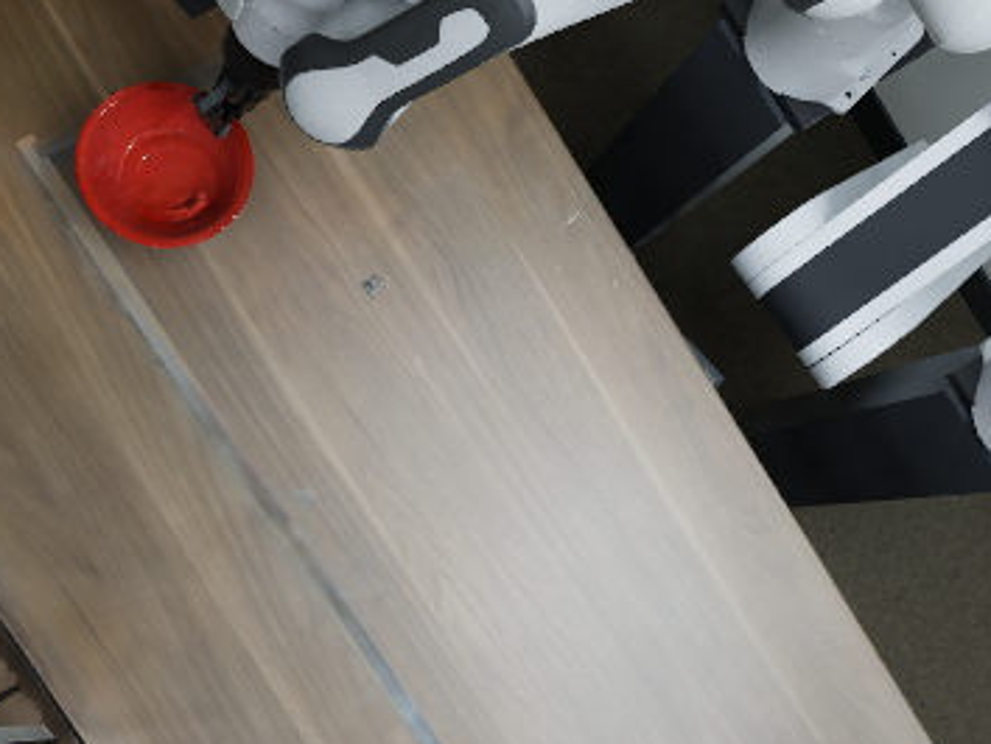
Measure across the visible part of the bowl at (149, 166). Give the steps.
Actual size ≈ 16.2 cm
Edge pixels: (103, 103), (226, 226)
Size in the image = √((226 - 103)² + (226 - 103)²) = 174 px
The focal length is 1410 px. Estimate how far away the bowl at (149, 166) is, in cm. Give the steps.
Depth = focal length · actual size / size in the image = 1410 · 16.2 / 174 = 131.3 cm
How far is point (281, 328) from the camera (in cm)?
145.4
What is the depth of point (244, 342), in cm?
144.3
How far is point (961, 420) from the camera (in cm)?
165.6
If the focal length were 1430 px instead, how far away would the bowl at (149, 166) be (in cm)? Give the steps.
Depth = focal length · actual size / size in the image = 1430 · 16.2 / 174 = 133.1 cm
